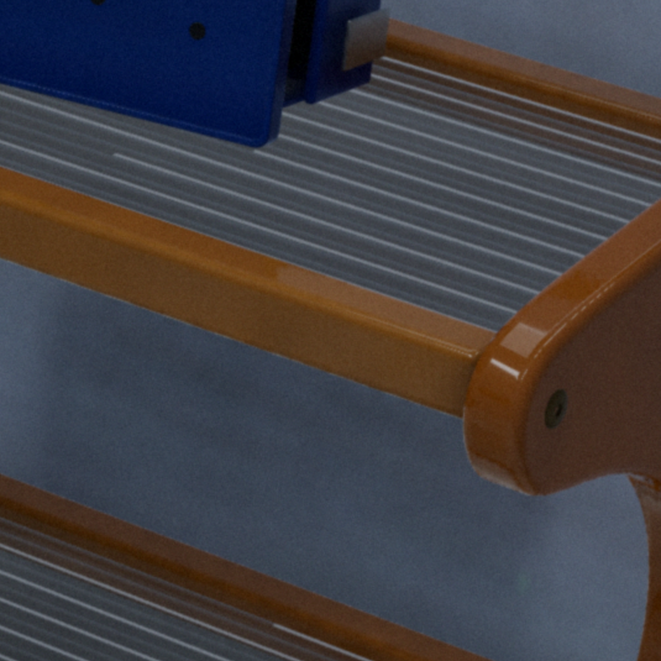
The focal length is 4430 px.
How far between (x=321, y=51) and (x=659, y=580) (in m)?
0.119

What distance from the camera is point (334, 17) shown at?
845mm

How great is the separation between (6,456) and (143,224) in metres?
0.278

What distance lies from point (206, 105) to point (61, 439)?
22.5 cm

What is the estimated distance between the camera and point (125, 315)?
103.3 centimetres

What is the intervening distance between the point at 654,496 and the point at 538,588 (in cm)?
16.2

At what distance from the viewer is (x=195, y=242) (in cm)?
79.1

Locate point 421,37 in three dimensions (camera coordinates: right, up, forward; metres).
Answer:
(0.019, 0.060, 0.903)

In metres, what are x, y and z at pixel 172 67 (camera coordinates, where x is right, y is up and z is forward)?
(-0.030, 0.050, 0.846)

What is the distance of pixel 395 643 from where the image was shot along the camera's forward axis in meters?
0.950

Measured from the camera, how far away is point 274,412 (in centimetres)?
100.9

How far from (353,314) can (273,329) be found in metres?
0.018

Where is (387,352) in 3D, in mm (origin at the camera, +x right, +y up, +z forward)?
(10, -4, 765)

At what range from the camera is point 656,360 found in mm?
782

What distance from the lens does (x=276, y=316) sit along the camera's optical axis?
777 millimetres

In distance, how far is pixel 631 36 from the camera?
922 mm

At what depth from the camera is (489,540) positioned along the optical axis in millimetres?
976
